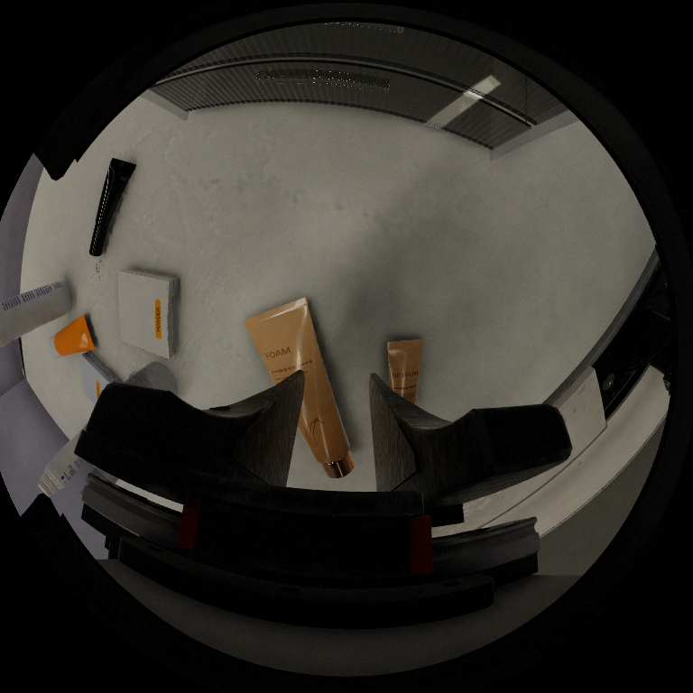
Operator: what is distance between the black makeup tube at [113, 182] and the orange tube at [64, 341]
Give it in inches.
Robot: About 8 inches
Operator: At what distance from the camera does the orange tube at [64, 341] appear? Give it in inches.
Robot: About 7 inches
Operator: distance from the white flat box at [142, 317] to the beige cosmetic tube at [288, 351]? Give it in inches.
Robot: About 5 inches
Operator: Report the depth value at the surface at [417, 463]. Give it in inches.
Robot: About 2 inches
